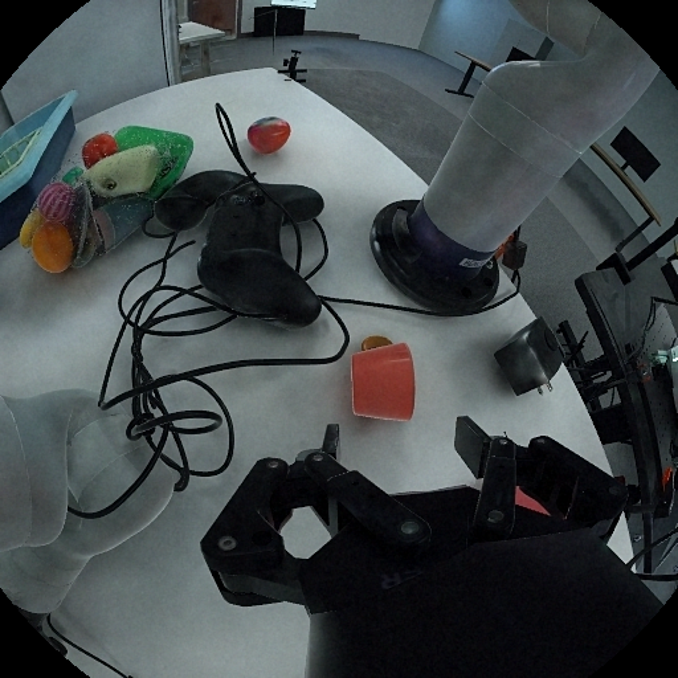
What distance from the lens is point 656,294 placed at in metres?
0.449

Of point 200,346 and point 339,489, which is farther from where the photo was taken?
point 200,346

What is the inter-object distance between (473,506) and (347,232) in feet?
0.924

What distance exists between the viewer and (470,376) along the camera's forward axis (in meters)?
0.255

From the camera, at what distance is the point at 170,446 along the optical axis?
187 millimetres

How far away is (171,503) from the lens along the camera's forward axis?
6.67 inches

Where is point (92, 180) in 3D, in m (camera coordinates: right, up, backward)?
(-0.257, 0.165, -0.191)

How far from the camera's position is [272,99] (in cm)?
42.5

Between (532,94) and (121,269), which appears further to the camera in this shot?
(121,269)

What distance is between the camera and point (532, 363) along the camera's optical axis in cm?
22.0

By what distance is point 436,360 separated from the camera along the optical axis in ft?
0.838

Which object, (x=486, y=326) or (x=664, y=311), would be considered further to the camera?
(x=664, y=311)

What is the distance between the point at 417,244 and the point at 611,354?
1.200ft

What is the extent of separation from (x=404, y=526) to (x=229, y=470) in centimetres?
16.7

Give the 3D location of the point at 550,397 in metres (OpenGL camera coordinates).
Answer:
(0.240, -0.067, -0.264)

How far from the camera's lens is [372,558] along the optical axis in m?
0.060

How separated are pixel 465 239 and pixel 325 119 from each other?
14.78 inches
